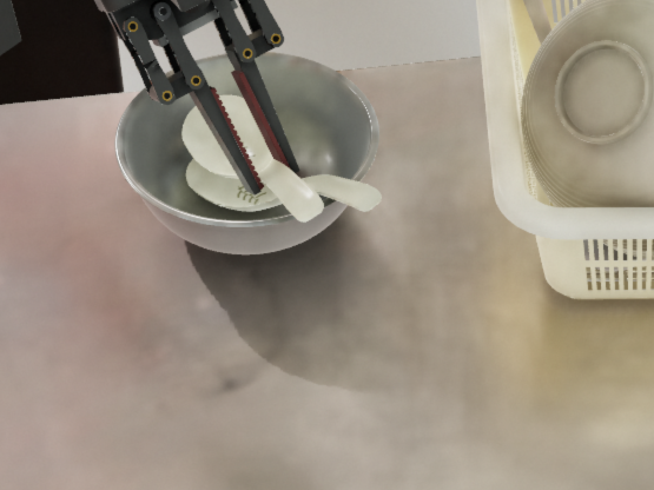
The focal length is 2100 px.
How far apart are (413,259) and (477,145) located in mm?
118

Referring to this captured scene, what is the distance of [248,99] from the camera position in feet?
4.218

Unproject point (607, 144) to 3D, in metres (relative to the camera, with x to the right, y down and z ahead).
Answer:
(0.164, -0.059, 1.220)

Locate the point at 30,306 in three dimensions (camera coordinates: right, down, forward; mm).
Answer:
(-187, 39, 1324)

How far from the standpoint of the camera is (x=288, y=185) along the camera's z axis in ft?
4.156

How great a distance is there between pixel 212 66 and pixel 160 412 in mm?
260

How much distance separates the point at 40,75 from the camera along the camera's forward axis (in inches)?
69.44

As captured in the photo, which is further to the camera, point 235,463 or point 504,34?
point 504,34

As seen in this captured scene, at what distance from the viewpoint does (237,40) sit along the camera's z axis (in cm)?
126.3

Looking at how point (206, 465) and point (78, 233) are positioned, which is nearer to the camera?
point (206, 465)

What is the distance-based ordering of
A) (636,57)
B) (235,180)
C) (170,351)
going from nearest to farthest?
(636,57)
(170,351)
(235,180)

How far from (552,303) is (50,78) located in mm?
614

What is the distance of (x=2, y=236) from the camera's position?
1.370m

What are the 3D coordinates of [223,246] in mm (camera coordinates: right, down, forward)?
(-65, 1, 1313)

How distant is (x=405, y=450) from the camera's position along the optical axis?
1.235m

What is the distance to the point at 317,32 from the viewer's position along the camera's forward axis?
2.739 m

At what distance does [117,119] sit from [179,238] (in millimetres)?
127

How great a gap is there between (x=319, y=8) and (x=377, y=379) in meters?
1.551

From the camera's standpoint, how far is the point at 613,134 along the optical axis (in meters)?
1.213

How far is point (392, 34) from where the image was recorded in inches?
107.59

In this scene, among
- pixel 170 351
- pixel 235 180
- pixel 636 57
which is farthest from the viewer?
pixel 235 180

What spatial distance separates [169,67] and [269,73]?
1.305m

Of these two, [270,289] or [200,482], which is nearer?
[200,482]
